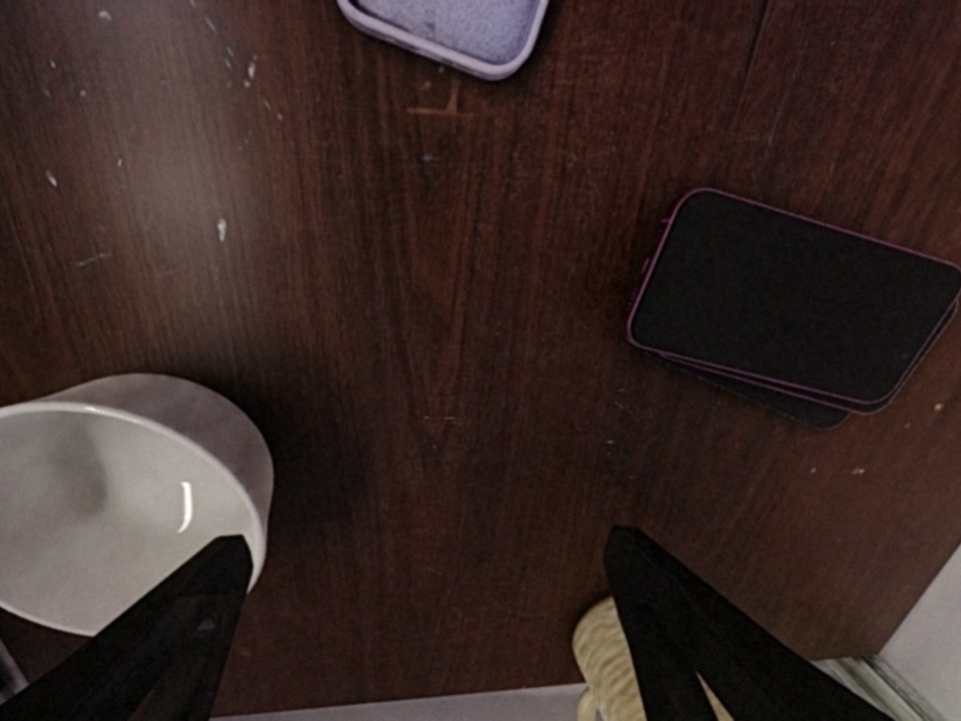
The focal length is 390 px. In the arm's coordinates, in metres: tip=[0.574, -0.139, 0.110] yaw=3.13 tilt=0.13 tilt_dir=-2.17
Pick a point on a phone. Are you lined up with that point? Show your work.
Phone: at (807, 278)
Going straight down, the gripper lands at: (412, 360)
Error right in the picture ≈ 0.177 m
Error up in the picture ≈ 0.045 m
Picture right, in the arm's axes = (cos(yaw), sin(yaw)) = (cos(3.13), sin(3.13)) = (-1.000, 0.012)
Picture up, in the arm's axes = (-sin(yaw), cos(yaw)) = (-0.012, -1.000)
Move = error right * picture right + error up * picture up = 0.177 * (-1.000, 0.012) + 0.045 * (-0.012, -1.000) = (-0.178, -0.043) m
Target = tip + move = (0.574, -0.139) + (-0.178, -0.043) = (0.396, -0.182) m
Length of the move = sqrt((-0.178)^2 + (-0.043)^2) = 0.183 m
Lined up (within 0.02 m)? 0.183 >= 0.02, so no
